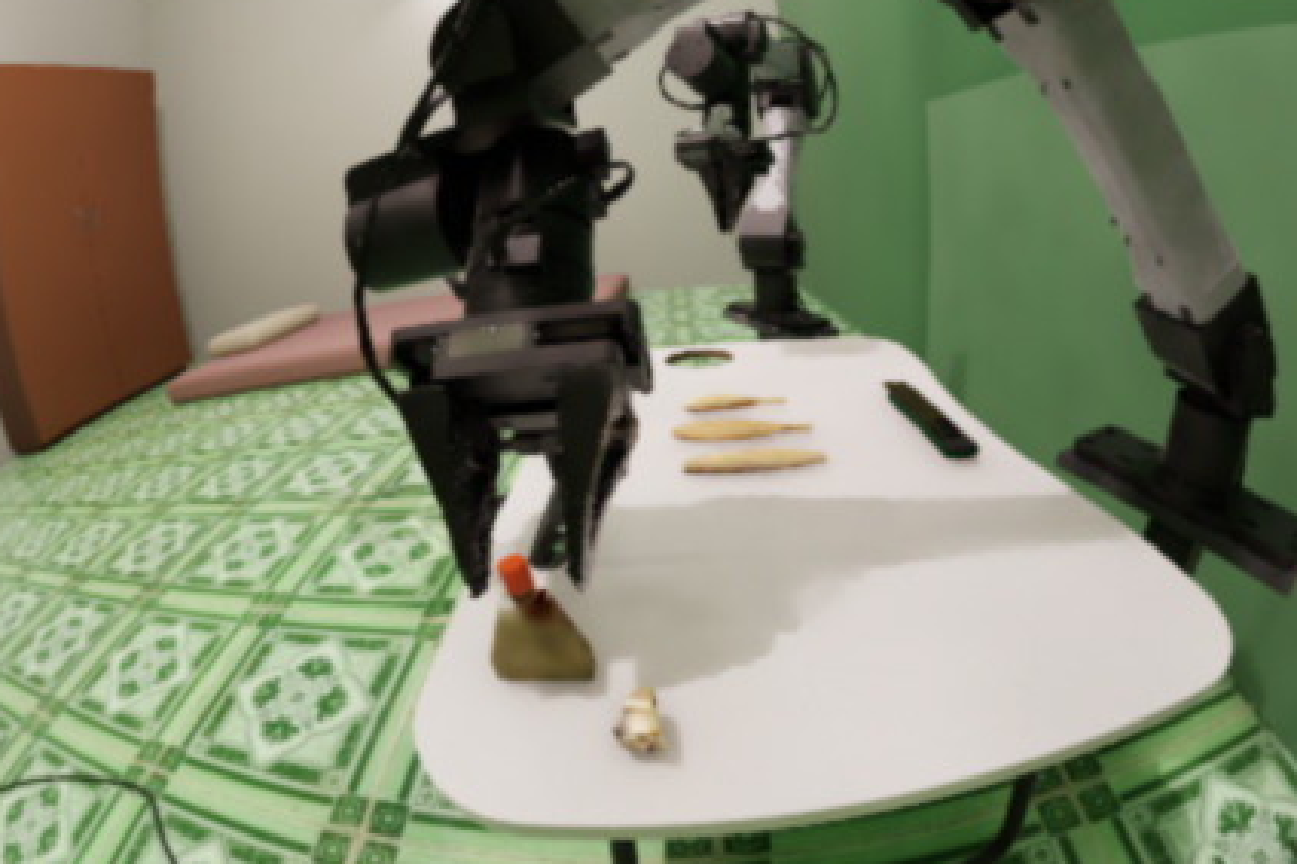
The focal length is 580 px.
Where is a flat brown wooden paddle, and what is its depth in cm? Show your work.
Position in the image: (737, 428)
Edge pixels: (672, 434), (799, 424)
Span in pixels = sqrt((799 - 672)**2 + (434 - 424)**2) = 127 px
Actual span ~ 9.8 cm
Depth = focal length * actual span / span in pixels = 580 * 9.8 / 127 = 44.8 cm
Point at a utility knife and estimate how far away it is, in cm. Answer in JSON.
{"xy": [910, 407], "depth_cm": 43.8}
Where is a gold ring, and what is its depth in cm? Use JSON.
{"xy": [645, 737], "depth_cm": 17.9}
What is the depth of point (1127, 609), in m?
0.213
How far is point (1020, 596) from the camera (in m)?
0.238
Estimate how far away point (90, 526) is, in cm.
86.2
